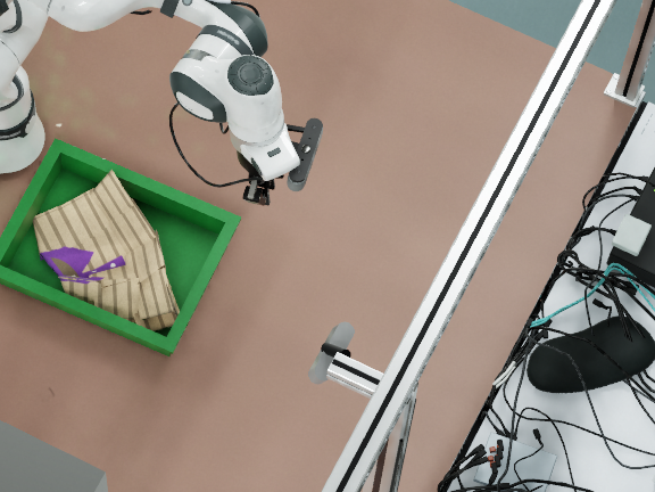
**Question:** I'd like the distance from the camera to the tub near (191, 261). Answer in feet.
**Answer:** 14.7 ft

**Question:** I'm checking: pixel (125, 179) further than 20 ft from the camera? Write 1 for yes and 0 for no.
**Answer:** 0

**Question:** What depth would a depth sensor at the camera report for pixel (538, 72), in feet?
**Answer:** 15.4 ft

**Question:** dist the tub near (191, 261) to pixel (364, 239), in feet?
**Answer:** 1.0 ft

